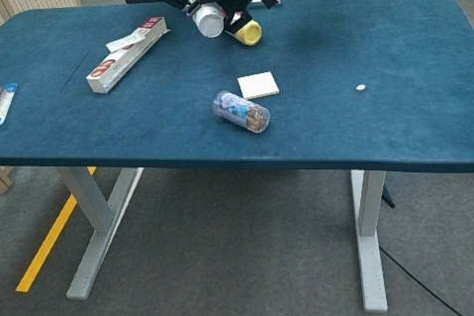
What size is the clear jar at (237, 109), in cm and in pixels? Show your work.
Actual span ~ 11.0 cm
Edges: (218, 101), (268, 124)
Apparent span = sqrt((268 - 218)**2 + (124 - 101)**2) = 55 px
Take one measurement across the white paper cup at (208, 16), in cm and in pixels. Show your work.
Actual span ~ 7.0 cm
Edges: (201, 5), (219, 33)
Apparent span = sqrt((219 - 201)**2 + (33 - 5)**2) = 33 px
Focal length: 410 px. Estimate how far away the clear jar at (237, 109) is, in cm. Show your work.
Depth = focal length * actual span / apparent span = 410 * 11.0 / 55 = 82.0 cm
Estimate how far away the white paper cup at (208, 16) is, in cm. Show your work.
Depth = focal length * actual span / apparent span = 410 * 7.0 / 33 = 87.0 cm
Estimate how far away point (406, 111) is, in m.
0.80
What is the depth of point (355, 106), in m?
0.83
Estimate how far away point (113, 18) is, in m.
1.27
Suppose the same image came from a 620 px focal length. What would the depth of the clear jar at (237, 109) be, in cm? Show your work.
Depth = focal length * actual span / apparent span = 620 * 11.0 / 55 = 124.0 cm
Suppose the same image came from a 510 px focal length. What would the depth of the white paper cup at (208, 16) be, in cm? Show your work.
Depth = focal length * actual span / apparent span = 510 * 7.0 / 33 = 108.2 cm
